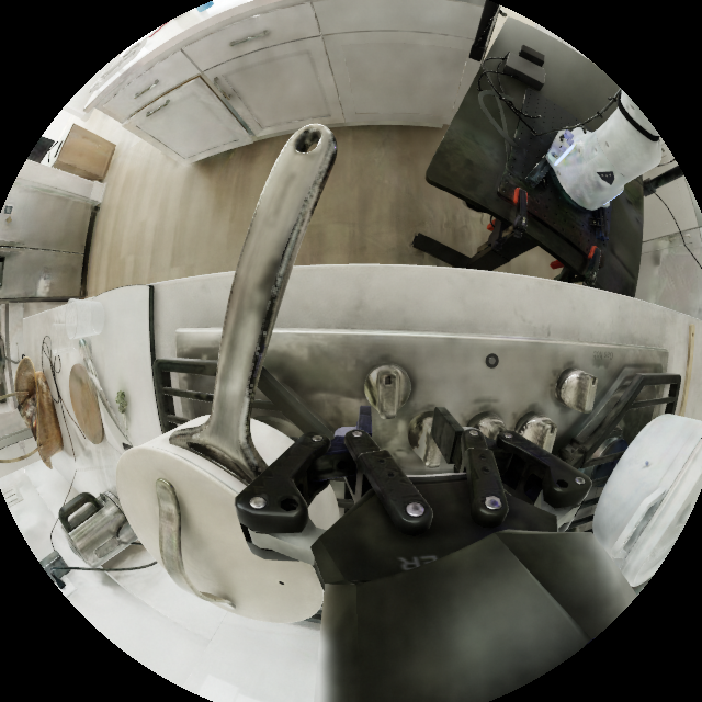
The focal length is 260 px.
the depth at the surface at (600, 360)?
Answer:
218 mm
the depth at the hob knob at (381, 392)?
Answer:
212 mm
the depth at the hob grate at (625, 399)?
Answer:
186 mm
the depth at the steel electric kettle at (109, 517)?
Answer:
321 mm
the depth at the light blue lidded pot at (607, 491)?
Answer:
177 mm
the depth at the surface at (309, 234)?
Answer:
1181 mm
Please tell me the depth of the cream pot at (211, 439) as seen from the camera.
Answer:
130 mm
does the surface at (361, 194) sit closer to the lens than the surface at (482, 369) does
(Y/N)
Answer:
N
